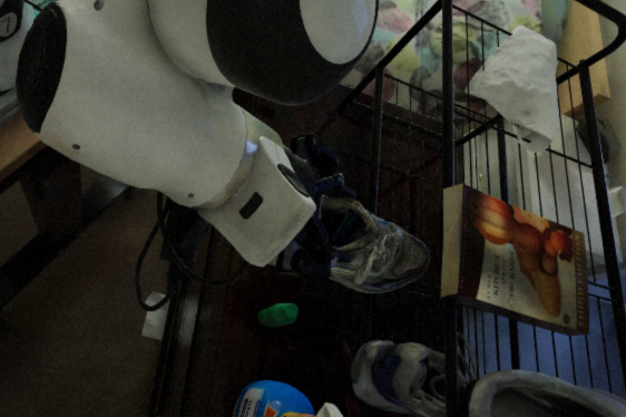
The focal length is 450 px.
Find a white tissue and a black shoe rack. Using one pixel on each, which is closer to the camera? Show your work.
White tissue: at (528, 52), depth ≈ 67.0 cm
Black shoe rack: at (447, 129), depth ≈ 57.6 cm
Comparison: 57.6 < 67.0
Closer: black shoe rack
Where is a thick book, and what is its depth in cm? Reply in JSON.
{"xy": [508, 264], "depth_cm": 50.8}
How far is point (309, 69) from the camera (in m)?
0.23
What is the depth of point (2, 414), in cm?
120.5
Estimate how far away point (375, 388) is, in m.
0.57
